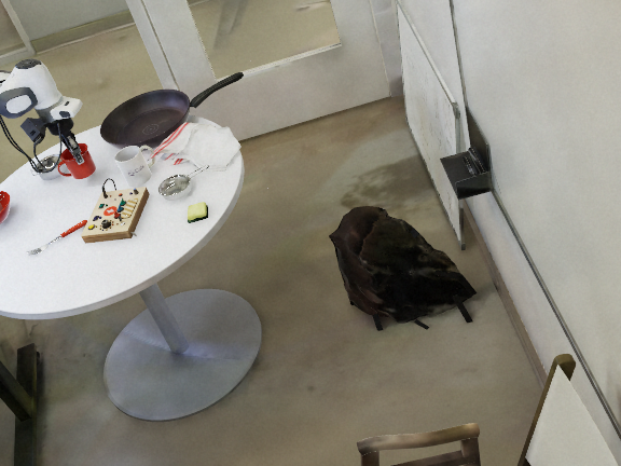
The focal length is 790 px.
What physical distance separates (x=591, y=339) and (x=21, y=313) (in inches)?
55.86

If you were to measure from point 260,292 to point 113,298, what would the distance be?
3.288 ft

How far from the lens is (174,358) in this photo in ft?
9.209

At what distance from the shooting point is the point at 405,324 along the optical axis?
269.6 centimetres

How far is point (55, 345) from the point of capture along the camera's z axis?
10.028 feet

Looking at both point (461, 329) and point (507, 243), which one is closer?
point (507, 243)

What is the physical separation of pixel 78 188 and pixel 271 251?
3.015 feet

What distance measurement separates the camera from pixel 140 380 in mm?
2775

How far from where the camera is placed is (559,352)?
205.5cm

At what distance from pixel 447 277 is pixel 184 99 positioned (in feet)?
3.464

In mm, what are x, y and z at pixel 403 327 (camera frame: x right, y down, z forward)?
(316, 320, 2687)

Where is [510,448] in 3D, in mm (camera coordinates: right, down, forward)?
(568, 611, 2257)

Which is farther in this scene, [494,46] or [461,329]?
[461,329]

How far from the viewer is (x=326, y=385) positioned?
2584 millimetres

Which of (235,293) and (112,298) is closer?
(112,298)

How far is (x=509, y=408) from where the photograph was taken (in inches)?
92.68

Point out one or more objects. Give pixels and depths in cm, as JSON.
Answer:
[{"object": "whiteboard", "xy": [441, 111], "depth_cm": 274.9}, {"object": "black frying pan", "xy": [157, 118], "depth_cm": 266.2}, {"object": "white mug", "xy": [135, 175], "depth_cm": 236.2}, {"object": "red mug", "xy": [69, 161], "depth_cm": 240.3}, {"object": "white towel", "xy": [204, 146], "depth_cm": 242.4}, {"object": "dark rucksack", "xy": [411, 265], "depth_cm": 255.2}]

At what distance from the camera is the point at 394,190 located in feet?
10.645
